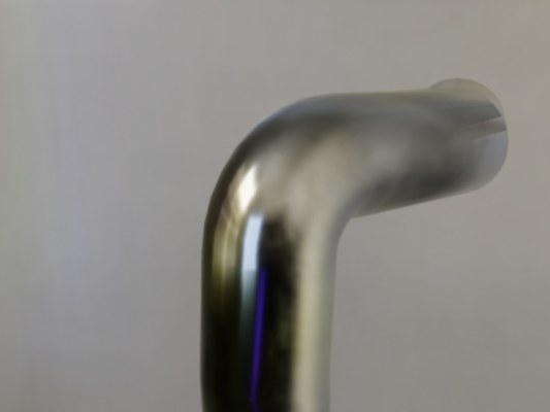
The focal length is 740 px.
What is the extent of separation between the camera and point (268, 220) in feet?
0.31

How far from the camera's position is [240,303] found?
0.317 feet

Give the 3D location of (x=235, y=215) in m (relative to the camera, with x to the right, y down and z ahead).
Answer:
(-0.005, 0.001, 0.096)

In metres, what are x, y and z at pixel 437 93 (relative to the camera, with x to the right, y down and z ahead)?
(0.026, -0.018, 0.121)

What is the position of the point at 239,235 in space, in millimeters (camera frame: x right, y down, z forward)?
(-5, 4, 95)

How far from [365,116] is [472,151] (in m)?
0.03

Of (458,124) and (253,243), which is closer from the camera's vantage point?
(253,243)

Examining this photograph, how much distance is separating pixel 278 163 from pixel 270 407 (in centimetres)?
3.3

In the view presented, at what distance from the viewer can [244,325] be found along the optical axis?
0.319 ft

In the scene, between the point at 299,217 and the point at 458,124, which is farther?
the point at 458,124

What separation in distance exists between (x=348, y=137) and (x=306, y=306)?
23mm

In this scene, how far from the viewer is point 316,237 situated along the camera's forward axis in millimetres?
96

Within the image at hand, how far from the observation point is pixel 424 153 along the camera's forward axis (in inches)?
4.33

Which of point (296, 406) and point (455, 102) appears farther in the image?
point (455, 102)

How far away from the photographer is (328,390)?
0.350 feet

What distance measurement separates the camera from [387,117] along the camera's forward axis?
10.6 cm

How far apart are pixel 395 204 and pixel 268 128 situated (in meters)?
0.03

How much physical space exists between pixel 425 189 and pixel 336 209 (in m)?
0.02

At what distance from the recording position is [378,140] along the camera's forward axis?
10.2 centimetres

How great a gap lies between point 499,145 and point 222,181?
2.06 inches

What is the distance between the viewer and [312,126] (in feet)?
0.32
